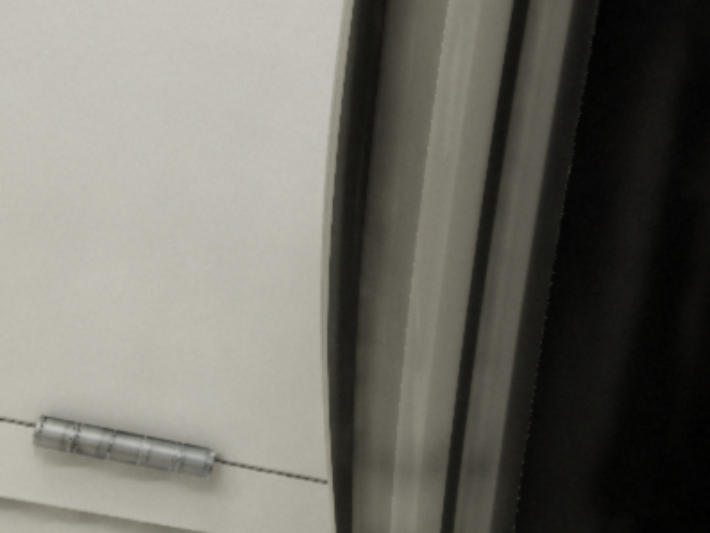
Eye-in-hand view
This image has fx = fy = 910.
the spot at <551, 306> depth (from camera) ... 0.14 m
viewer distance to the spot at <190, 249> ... 0.72 m
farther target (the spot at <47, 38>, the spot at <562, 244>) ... the spot at <47, 38>
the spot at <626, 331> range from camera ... 0.14 m
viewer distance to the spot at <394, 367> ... 0.35 m
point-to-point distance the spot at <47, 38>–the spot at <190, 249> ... 0.19 m
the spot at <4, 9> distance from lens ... 0.73 m
